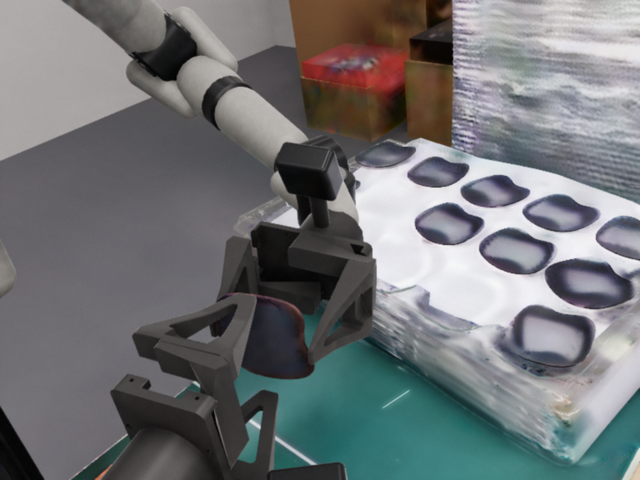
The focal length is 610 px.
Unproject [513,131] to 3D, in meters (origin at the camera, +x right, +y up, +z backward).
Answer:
(0.297, 0.167, -0.937)

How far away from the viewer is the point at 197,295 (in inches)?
85.24

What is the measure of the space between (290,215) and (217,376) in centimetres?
51.7

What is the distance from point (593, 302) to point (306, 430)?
31.2 centimetres

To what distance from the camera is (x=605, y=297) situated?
59.9 cm

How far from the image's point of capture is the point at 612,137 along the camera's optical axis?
83.8cm

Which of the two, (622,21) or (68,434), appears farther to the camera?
(68,434)

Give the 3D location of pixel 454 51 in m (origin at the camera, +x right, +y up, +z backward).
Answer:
(0.207, 0.290, -0.940)

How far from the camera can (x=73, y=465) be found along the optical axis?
5.276 ft

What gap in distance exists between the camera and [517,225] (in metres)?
0.729

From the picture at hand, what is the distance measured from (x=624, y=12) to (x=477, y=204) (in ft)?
0.968

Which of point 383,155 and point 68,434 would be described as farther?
point 68,434

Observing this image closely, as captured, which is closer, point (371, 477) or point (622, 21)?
point (371, 477)

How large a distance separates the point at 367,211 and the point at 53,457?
4.241ft

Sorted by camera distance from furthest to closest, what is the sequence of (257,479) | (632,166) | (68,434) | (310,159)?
(68,434)
(632,166)
(310,159)
(257,479)

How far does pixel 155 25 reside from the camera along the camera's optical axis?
0.712m

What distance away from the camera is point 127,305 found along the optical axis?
2170 millimetres

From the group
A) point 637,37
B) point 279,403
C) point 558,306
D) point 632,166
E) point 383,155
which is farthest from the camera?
point 383,155

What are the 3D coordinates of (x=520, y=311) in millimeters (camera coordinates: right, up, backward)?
(197, -70, -601)

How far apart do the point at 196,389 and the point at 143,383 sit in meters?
0.363

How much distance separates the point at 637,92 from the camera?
0.787 meters

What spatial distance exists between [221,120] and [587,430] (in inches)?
19.38

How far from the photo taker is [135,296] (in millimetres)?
2211
